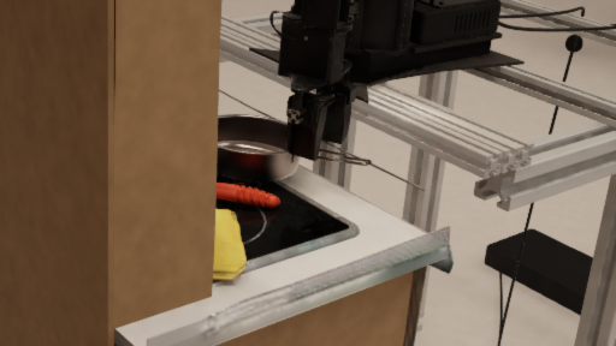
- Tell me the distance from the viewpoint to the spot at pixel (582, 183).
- It's 919 mm away.
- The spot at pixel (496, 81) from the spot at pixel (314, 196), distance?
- My estimate is 315 mm.
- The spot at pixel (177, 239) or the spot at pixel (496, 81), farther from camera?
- The spot at pixel (496, 81) is the more distant one.
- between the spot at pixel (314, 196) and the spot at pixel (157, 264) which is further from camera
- the spot at pixel (314, 196)
